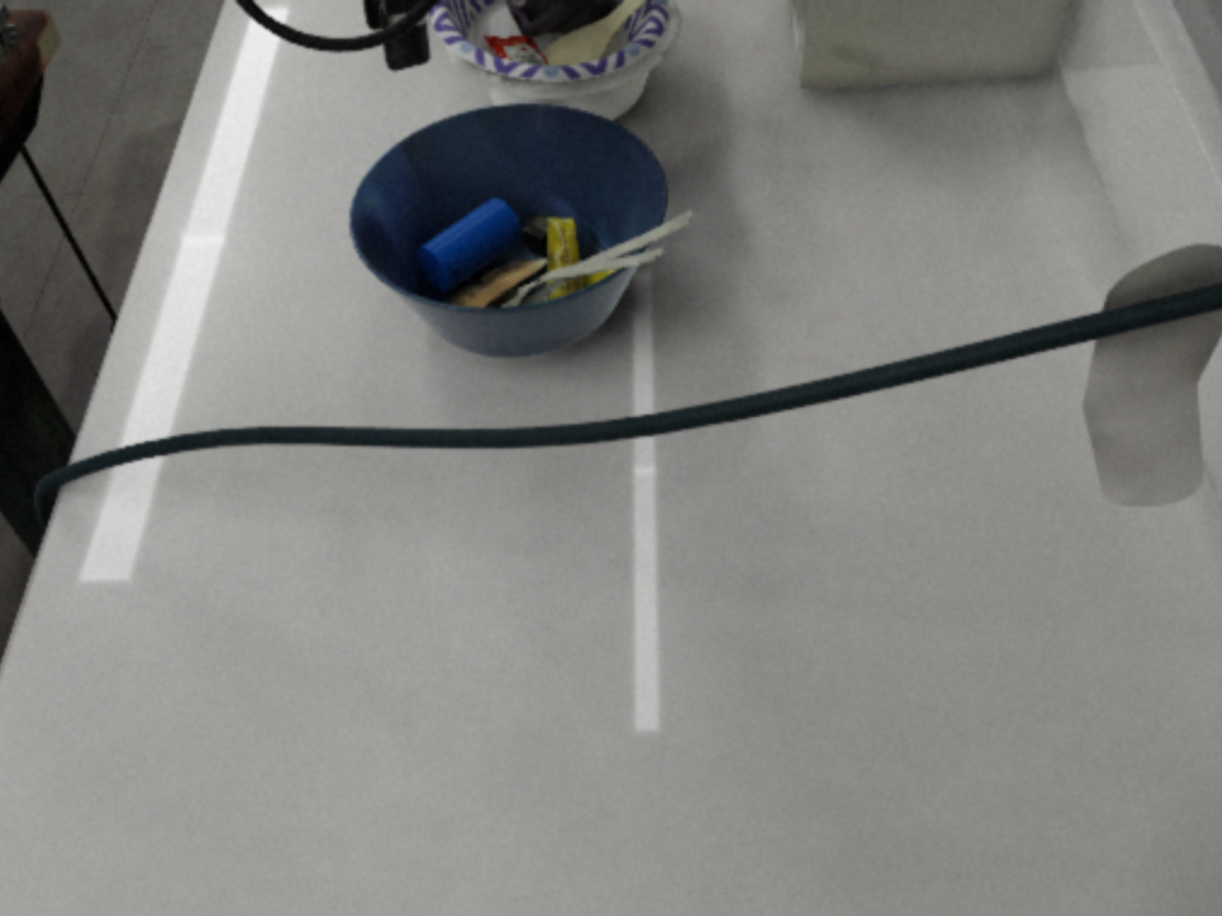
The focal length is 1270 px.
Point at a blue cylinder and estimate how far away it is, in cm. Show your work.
Location: (444, 259)
Edge pixels: (424, 276), (515, 212)
Size in pixels = sqrt((515 - 424)^2 + (276 - 212)^2) = 111 px
Physical size: about 6.6 cm
Depth = focal length * physical size / size in pixels = 1270 * 6.6 / 111 = 75.5 cm
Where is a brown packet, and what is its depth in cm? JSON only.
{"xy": [478, 290], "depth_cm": 73.1}
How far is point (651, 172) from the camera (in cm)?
70.5
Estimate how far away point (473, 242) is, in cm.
73.3
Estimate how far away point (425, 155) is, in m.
0.745
